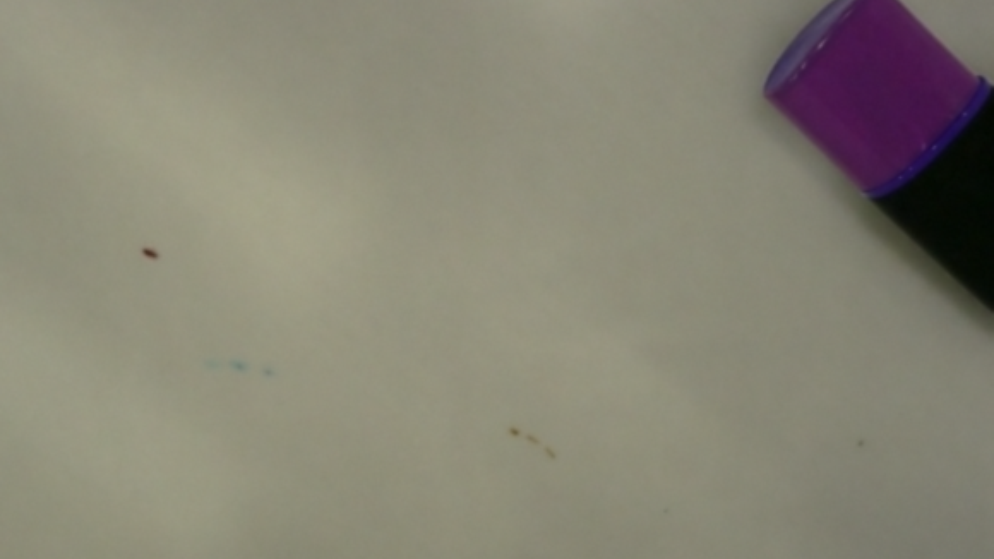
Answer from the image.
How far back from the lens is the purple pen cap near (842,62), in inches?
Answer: It's roughly 5 inches from the lens.
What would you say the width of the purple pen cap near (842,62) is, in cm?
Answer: Approximately 3 centimeters.
